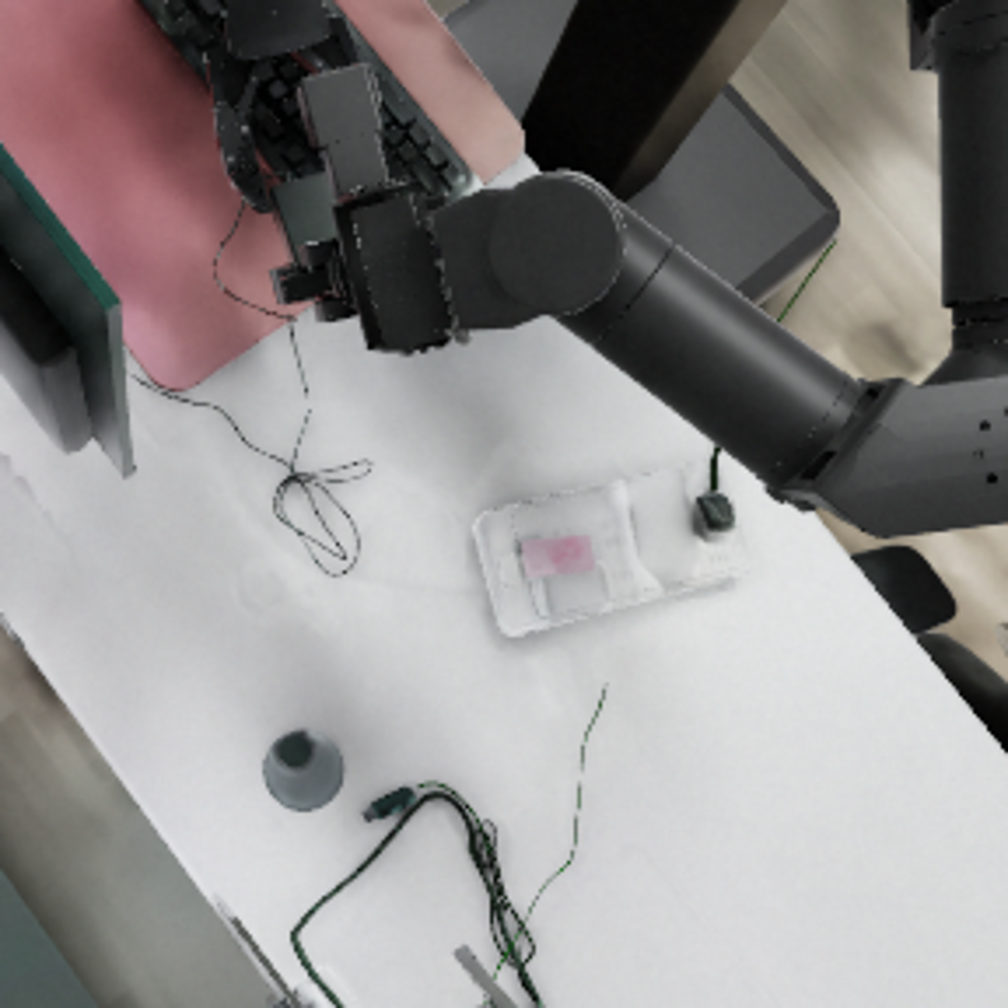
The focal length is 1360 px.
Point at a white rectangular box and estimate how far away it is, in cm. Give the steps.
Position in the image: (663, 551)
Edge pixels: (487, 578), (703, 520)
Apparent size = √((703 − 487)² + (578 − 520)²) = 224 px
Physical size ≈ 19.1 cm
Distance from the camera = focal length × physical size ÷ apparent size = 1360 × 19.1 ÷ 224 = 116.0 cm
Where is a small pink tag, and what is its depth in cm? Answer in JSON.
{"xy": [575, 561], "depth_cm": 112.8}
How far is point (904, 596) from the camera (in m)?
1.242
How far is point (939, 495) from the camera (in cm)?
70.4
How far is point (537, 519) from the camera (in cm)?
113.5
